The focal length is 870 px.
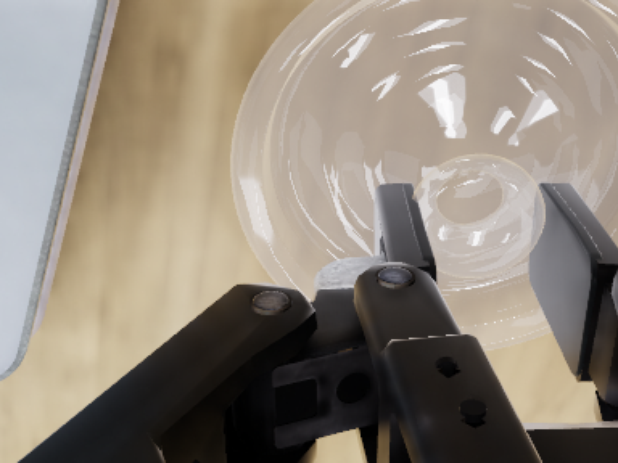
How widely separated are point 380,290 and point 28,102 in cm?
7.0

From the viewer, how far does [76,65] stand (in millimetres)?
144

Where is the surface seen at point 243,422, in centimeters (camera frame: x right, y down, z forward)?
(-0.9, 2.7, 12.4)

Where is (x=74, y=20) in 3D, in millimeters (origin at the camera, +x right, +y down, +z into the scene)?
(-37, -34, 140)

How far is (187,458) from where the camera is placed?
0.329 feet

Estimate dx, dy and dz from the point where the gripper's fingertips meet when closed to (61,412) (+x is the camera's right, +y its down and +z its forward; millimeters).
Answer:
(-96, 48, 54)

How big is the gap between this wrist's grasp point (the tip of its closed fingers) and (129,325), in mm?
88

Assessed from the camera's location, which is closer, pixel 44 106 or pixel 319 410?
pixel 319 410

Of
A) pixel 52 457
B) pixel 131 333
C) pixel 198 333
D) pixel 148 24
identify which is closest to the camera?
pixel 52 457

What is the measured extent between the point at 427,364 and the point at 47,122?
0.278ft

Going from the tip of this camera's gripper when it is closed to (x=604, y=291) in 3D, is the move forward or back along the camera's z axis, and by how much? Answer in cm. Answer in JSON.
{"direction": "back", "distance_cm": 3.7}

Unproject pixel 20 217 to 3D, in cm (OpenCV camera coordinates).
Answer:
(-5.3, -0.3, 16.0)

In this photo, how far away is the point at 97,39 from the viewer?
142 mm

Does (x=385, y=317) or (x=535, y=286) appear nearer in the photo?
(x=385, y=317)

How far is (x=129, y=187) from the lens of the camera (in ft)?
0.619

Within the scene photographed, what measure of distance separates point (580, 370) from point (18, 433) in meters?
0.153

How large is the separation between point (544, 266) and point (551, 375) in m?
0.067

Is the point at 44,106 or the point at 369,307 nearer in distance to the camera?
the point at 369,307

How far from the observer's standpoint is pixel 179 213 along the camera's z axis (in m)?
0.192

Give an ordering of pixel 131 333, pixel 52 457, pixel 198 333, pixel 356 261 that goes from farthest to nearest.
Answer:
pixel 131 333 > pixel 356 261 > pixel 198 333 > pixel 52 457

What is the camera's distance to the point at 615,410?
0.132 metres

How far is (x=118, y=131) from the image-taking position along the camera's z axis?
18.1 centimetres

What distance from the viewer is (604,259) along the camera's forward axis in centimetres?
13.5

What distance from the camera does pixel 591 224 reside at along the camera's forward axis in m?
0.147

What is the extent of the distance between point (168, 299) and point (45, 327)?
0.102 ft

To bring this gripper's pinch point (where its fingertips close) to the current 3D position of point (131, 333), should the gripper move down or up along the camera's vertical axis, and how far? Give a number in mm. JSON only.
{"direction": "down", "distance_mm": 26}
